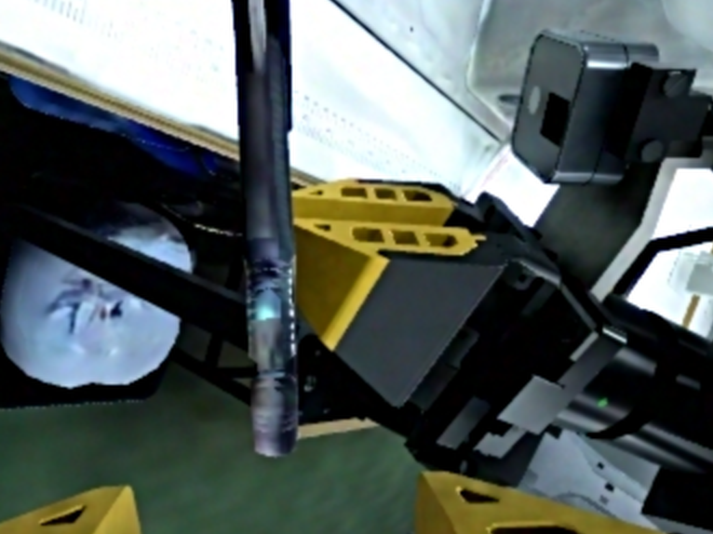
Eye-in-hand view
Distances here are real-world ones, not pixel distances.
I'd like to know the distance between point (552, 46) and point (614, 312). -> roughly 0.093 metres
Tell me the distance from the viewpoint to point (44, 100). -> roughly 0.823 metres
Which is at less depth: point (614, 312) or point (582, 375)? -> point (582, 375)
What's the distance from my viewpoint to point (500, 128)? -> roughly 0.623 metres
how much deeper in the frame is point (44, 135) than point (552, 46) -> roughly 0.807 metres
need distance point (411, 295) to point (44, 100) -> roughly 0.830 metres
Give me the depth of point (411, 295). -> roughly 0.176 metres
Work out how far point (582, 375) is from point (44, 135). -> roughly 1.062 metres
